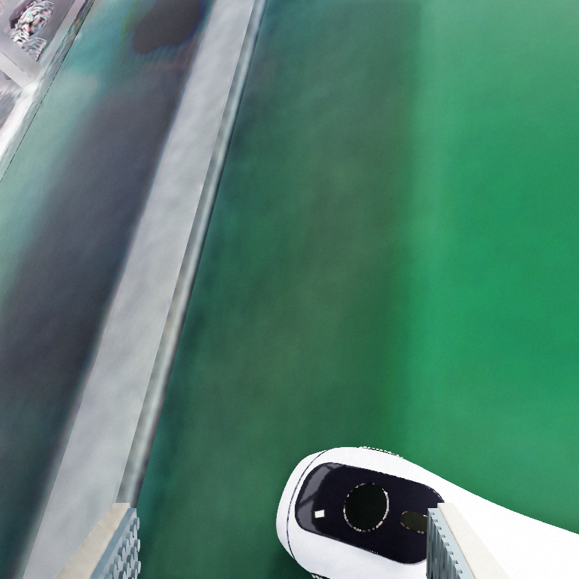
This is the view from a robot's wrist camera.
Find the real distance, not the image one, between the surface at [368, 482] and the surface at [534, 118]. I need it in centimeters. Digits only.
32.2

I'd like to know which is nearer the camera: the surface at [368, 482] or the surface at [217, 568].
surface at [368, 482]

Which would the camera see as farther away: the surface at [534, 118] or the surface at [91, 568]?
surface at [534, 118]

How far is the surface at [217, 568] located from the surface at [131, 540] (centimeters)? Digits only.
30.3

